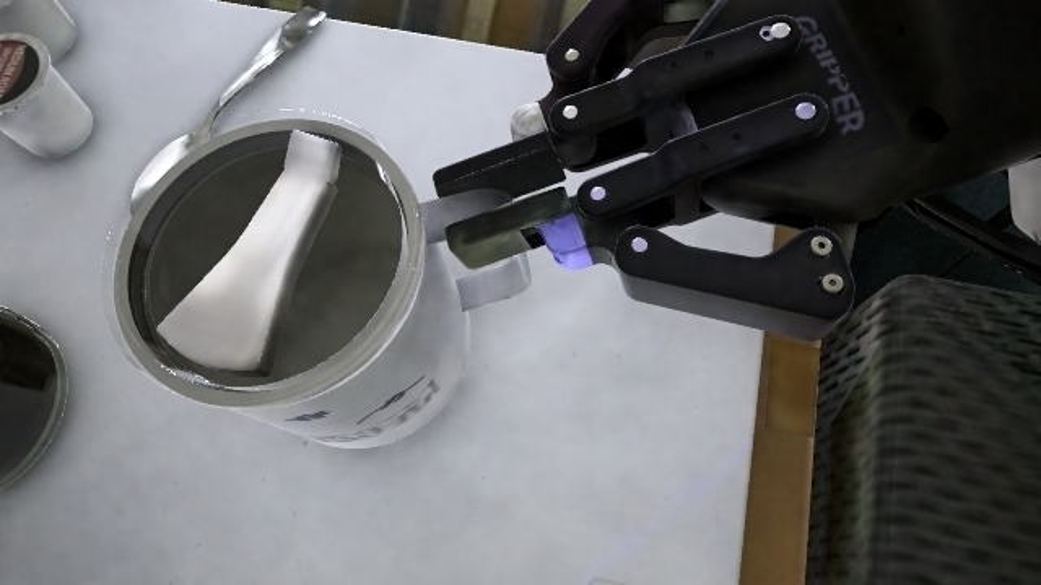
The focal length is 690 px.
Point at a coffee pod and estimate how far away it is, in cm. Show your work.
Pixel: (47, 109)
Opposite edges: (46, 48), (46, 157)
Size in pixels = 157 - 48 = 109 px
Physical size ≈ 5.8 cm
Distance from the camera = focal length · physical size / size in pixels = 690 · 5.8 / 109 = 36.7 cm
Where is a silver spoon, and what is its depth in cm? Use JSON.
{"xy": [265, 56], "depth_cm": 37.8}
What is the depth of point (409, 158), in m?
0.36
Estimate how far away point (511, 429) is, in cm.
30.7
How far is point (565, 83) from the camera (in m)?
0.21
